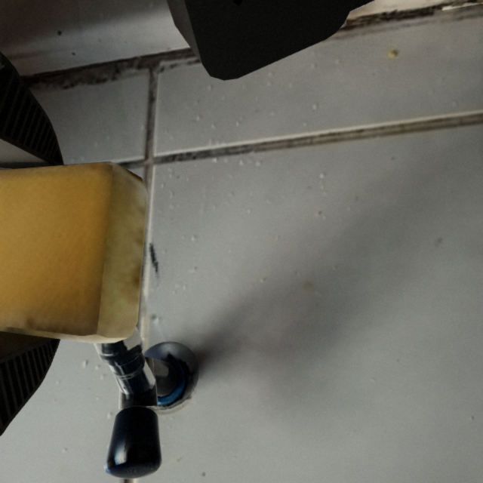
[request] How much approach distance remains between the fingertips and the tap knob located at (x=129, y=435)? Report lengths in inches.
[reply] roughly 2.9 inches
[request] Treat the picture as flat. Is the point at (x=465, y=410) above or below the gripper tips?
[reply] below
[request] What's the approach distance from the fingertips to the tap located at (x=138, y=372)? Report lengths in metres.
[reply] roughly 0.089 metres
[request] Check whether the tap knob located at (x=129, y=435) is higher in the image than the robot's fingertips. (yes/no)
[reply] no
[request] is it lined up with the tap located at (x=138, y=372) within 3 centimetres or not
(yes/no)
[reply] no
